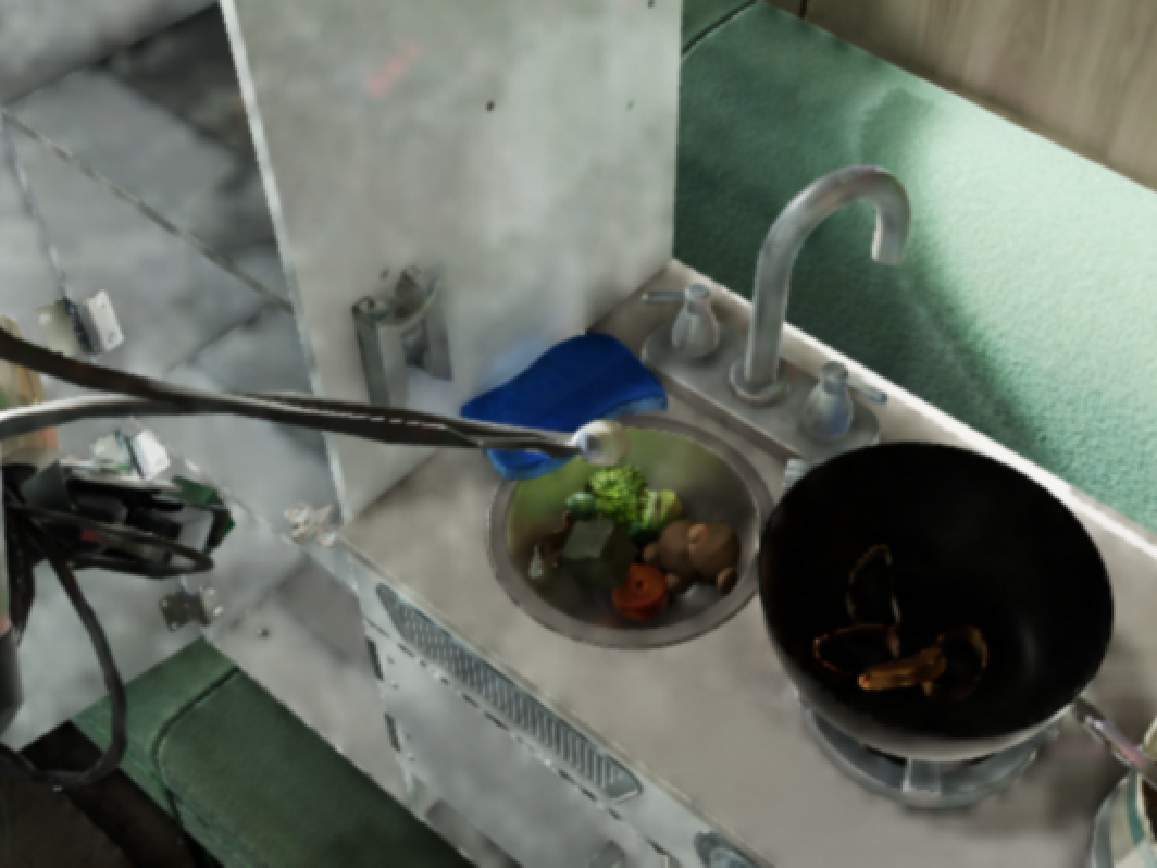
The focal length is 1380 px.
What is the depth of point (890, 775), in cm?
67.6
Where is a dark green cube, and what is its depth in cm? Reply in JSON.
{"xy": [603, 544], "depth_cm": 79.7}
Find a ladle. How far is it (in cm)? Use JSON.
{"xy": [1129, 755], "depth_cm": 59.7}
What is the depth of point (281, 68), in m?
0.57
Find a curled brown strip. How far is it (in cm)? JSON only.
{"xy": [938, 690], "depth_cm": 67.4}
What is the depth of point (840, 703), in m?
0.61
